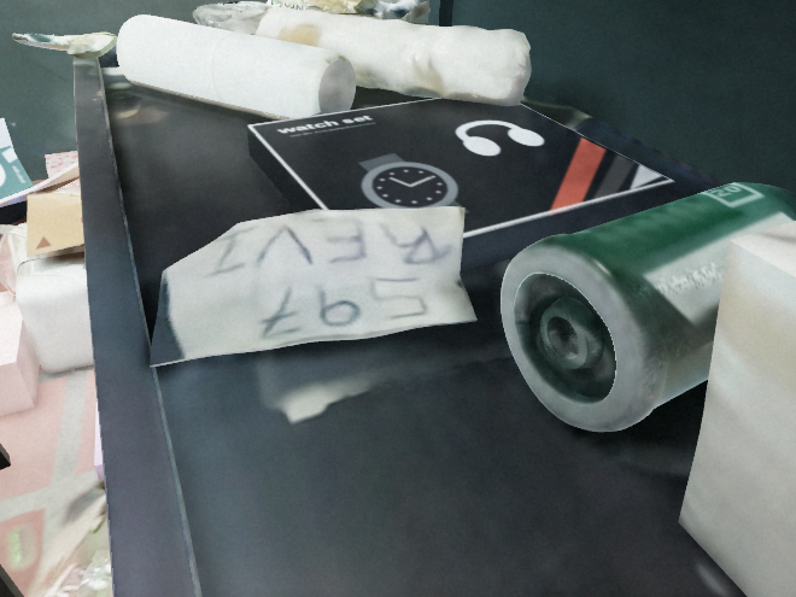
(1) Tell which is farther away: the white tube or the handwritten paper note.
Options: the handwritten paper note | the white tube
Solution: the white tube
(2) Along its longest axis, how long is the handwritten paper note?
Options: 14 cm | 6 cm | 9 cm | 23 cm
Solution: 14 cm
